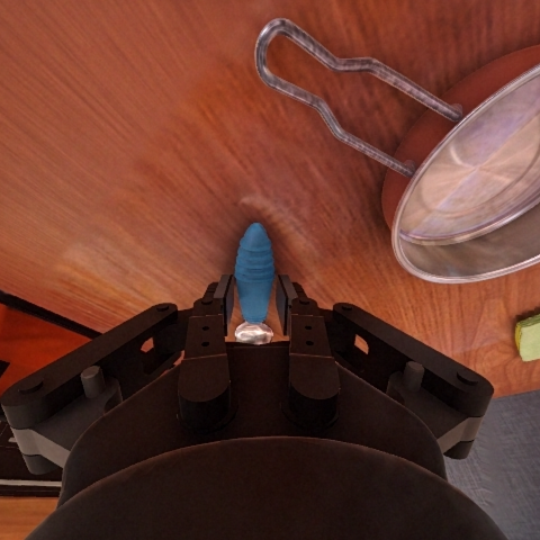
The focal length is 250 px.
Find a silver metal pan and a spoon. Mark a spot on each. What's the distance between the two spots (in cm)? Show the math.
Silver metal pan: at (474, 177), depth ≈ 12.2 cm
Spoon: at (259, 263), depth ≈ 13.6 cm
Gap in the image plane ≈ 11.4 cm
Depth gap = 13.6 − 12.2 = 1.4 cm
Distance = √(gap in the image plane² + depth gap²) = √(11.4² + 1.4²) = 11.5 cm
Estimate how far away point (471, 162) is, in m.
0.116
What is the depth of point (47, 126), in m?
0.100
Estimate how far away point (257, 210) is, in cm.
13.1
